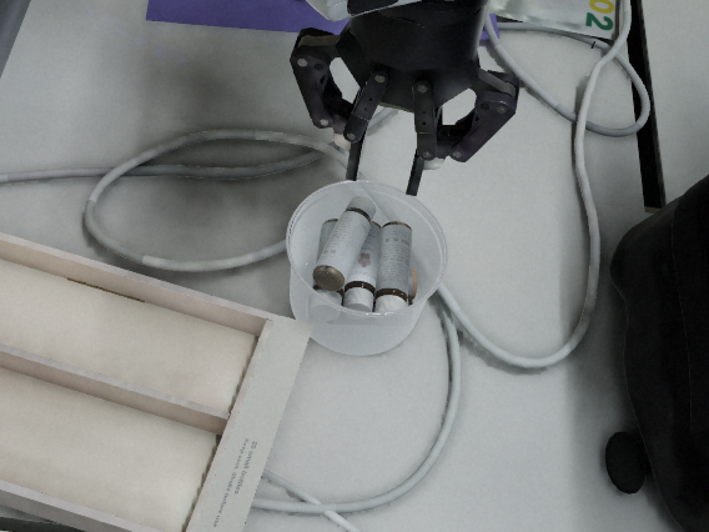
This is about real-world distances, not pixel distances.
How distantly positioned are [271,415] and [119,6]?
44.7cm

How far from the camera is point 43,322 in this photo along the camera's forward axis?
2.434 feet

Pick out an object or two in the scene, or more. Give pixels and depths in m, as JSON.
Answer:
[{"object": "small bottle", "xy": [337, 259], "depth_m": 0.723}, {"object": "light wooden divided tray", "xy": [165, 365], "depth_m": 0.735}]

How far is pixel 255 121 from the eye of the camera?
0.88 m

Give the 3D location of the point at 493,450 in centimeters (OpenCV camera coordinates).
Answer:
(9.8, 13.0, 73.4)

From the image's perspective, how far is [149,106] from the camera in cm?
87.6

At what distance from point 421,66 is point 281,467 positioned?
297 millimetres

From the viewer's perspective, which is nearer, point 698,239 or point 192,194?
point 698,239

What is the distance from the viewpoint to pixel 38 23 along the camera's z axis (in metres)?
0.92

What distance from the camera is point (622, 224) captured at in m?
0.87

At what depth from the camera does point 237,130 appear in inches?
33.67

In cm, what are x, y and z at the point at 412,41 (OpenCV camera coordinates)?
(3.1, -11.9, 54.9)

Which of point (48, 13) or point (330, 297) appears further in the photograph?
point (48, 13)

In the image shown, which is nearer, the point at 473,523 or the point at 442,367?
the point at 473,523

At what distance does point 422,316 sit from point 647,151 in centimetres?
40.2

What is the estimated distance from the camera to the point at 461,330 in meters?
0.79

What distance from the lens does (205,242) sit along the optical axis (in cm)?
80.4

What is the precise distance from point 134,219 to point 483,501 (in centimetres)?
34.1
